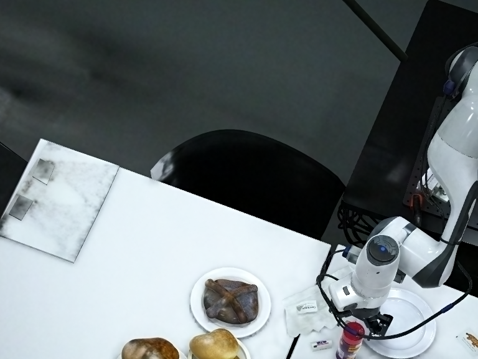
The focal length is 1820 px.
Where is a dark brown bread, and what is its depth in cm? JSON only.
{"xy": [217, 296], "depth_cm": 421.9}
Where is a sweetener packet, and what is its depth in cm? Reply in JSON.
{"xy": [303, 306], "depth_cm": 425.8}
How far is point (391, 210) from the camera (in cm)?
443.8
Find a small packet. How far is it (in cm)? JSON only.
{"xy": [472, 338], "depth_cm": 426.9}
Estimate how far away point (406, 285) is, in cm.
433.2
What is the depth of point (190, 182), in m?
4.550
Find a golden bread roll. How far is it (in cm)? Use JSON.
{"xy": [201, 344], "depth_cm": 409.6}
